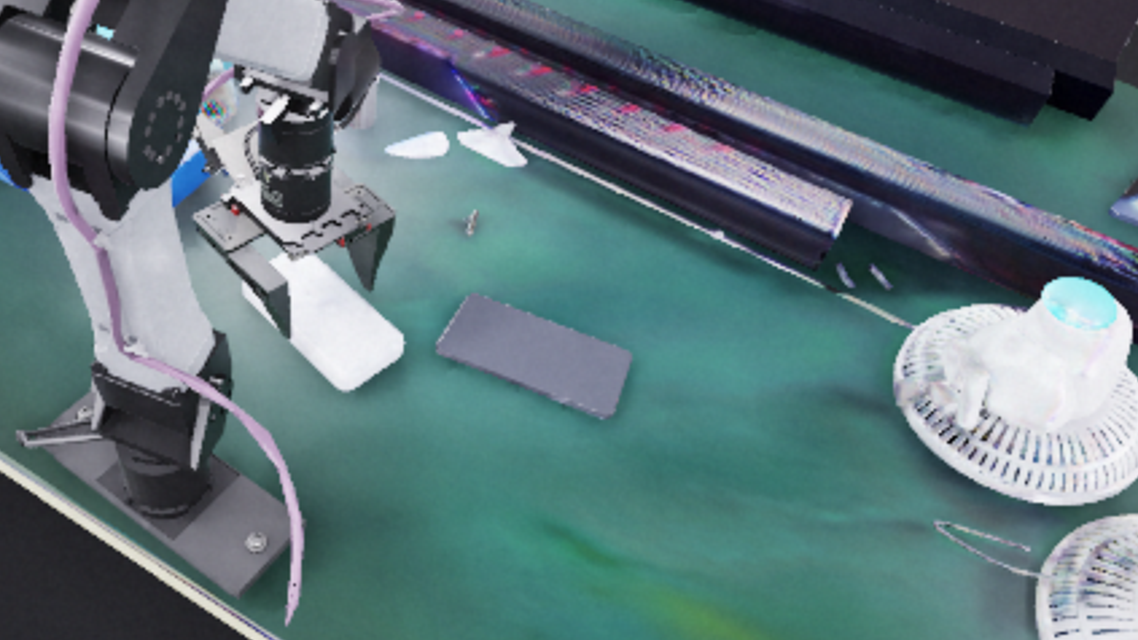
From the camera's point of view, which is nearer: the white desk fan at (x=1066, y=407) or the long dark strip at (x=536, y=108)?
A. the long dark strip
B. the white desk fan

B

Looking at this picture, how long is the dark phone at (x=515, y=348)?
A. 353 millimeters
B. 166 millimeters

B

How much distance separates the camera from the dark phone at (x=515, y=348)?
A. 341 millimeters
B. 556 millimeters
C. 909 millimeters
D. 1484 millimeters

C

